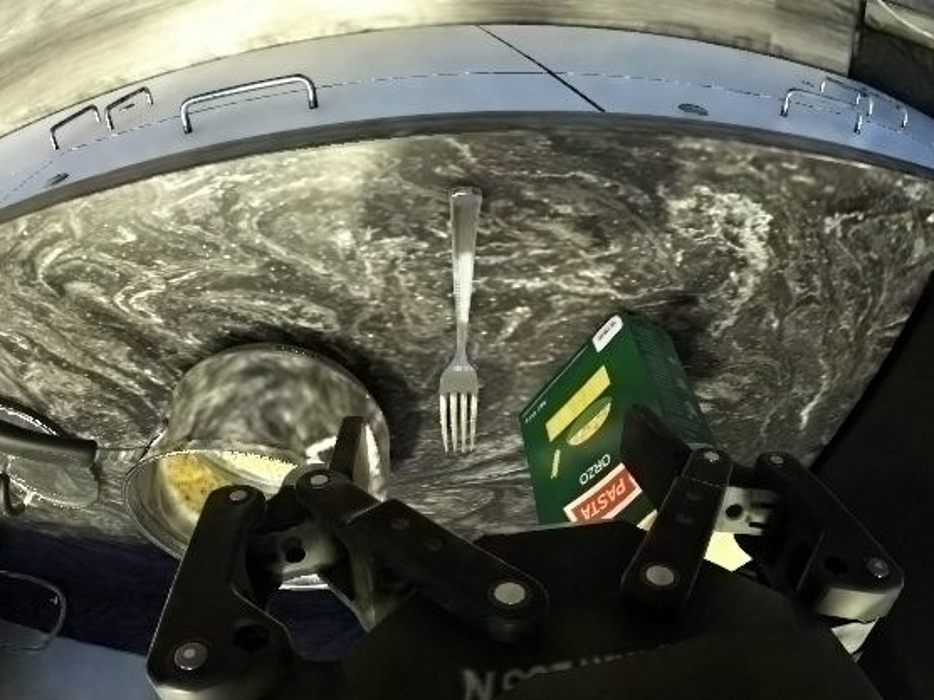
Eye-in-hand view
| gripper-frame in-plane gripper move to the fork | left by 0.000 meters / up by 0.064 meters |
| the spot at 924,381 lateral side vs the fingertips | right |
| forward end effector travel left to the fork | 0.102 meters |
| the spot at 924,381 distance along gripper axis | 0.088 meters |
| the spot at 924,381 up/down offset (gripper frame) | down by 0.028 meters |
